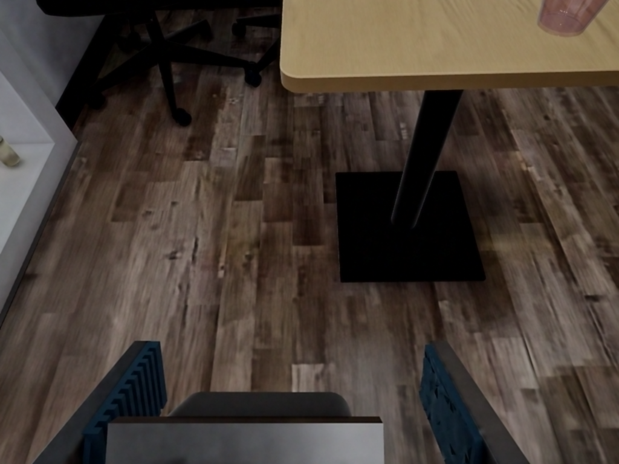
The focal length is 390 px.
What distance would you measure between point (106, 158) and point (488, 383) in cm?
138.7

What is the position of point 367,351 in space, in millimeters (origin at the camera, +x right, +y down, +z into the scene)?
(146, 304, 986)

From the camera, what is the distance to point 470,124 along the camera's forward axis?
1439mm

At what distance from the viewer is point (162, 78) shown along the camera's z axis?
1.461m

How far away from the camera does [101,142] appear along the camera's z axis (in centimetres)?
143.1

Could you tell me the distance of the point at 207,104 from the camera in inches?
60.50

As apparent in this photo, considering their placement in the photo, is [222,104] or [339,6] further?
[222,104]

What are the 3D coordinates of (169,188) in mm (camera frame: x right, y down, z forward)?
(-468, -146, 1301)

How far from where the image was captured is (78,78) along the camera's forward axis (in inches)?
59.58

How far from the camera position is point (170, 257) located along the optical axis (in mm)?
1152

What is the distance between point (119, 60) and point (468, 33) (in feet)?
5.554

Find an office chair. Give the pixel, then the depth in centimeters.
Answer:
(239, 27), 175.0 centimeters

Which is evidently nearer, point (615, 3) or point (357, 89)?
point (357, 89)

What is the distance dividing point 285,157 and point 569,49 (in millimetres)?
997

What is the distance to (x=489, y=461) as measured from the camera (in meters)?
0.089

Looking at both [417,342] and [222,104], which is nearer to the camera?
[417,342]

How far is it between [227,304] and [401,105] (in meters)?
1.003

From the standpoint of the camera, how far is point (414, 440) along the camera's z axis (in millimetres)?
874
